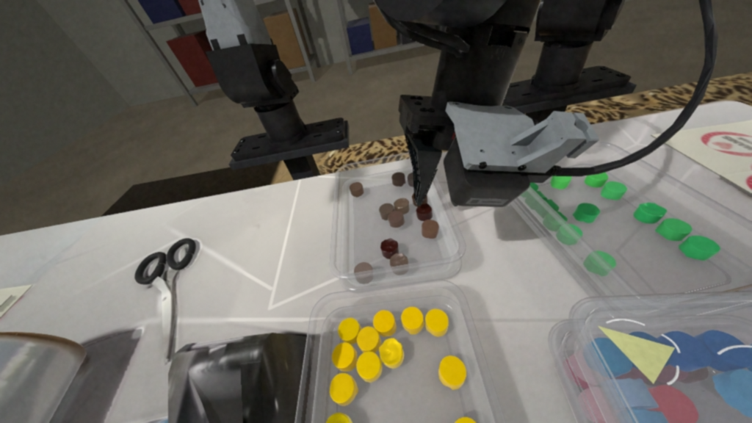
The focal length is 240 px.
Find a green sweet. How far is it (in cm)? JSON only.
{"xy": [580, 214], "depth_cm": 23.5}
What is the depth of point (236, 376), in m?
0.139
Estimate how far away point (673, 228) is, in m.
0.207
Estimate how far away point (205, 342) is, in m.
0.152
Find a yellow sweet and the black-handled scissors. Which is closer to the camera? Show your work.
Yellow sweet: at (456, 374), depth ≈ 16.2 cm
Black-handled scissors: at (167, 314), depth ≈ 24.4 cm
Compare the depths: 16.2 < 24.4
Closer to the camera: yellow sweet
